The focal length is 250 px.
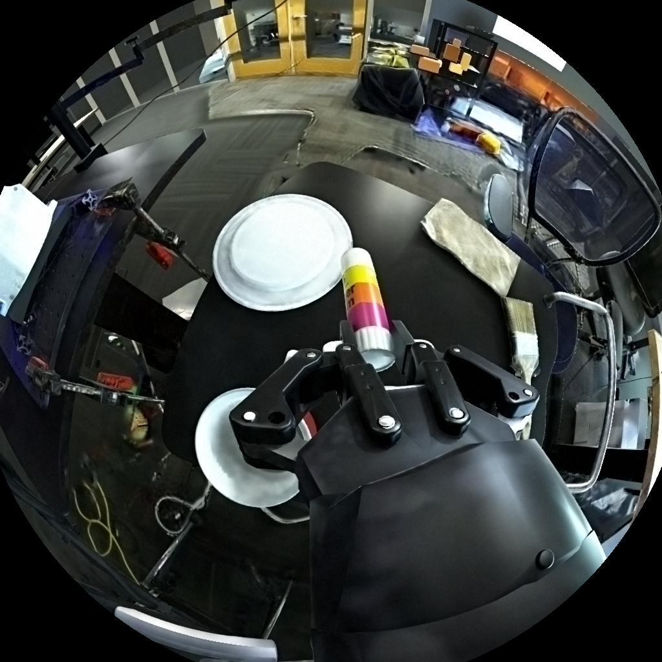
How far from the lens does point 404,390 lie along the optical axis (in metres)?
0.098

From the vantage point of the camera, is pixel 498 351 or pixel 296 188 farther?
pixel 296 188

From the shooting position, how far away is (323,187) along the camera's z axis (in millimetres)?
347

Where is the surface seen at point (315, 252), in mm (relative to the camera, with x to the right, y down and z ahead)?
(-19, -98, 296)

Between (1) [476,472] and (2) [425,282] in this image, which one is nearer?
(1) [476,472]

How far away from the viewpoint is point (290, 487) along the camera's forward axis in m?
0.158

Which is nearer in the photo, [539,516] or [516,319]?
[539,516]

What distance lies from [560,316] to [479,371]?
73.4 cm

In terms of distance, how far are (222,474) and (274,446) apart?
13.5 cm

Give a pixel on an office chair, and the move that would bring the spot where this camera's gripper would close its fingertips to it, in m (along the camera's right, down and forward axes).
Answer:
(562, 206), offset (0.782, -0.436, 0.333)

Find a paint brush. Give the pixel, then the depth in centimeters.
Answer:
[511, 307], 28.0 centimeters

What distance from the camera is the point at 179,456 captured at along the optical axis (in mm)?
238

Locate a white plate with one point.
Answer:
[262, 255]

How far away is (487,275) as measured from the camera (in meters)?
0.299

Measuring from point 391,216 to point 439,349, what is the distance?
203mm

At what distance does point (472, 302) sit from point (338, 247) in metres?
0.196

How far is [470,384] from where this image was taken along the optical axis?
0.121 m

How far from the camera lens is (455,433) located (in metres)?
0.071

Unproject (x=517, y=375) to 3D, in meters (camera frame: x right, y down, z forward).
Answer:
(0.248, 0.059, 0.259)

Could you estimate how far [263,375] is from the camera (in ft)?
0.881
